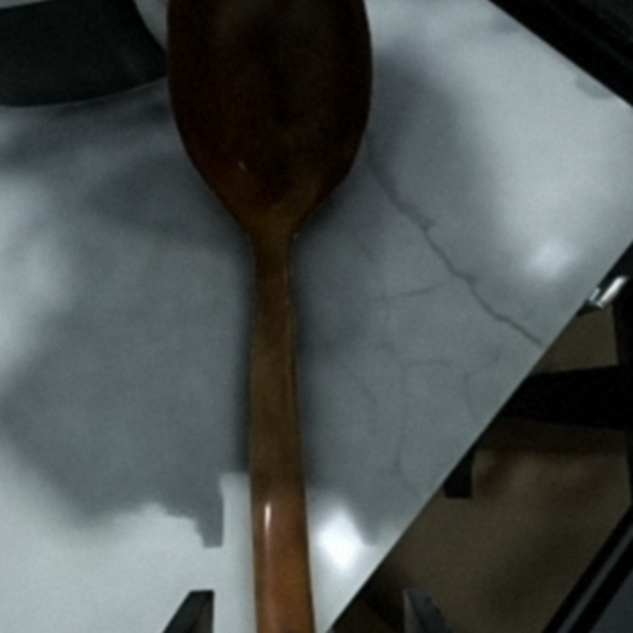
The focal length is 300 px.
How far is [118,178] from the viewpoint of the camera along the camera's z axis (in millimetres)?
164

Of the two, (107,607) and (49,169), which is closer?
(107,607)

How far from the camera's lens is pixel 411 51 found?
7.92 inches

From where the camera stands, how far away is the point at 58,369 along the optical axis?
131mm

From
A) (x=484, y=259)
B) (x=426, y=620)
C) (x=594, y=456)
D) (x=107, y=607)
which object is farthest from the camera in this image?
(x=594, y=456)

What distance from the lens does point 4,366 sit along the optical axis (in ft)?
0.43

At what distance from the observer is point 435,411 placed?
13.6 cm

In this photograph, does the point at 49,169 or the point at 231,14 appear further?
the point at 49,169

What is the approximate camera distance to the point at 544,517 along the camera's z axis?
3.035 ft

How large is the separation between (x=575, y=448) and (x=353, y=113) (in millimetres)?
1367

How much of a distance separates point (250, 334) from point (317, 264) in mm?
48

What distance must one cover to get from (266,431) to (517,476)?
122.5 cm

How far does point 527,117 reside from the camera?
0.630 feet

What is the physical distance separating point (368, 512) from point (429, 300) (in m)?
0.10

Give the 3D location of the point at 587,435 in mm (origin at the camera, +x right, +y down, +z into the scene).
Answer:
(954, 452, 1025)

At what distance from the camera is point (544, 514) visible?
929mm

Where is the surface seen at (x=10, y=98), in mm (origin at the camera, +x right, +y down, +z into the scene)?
(-153, -102, 166)
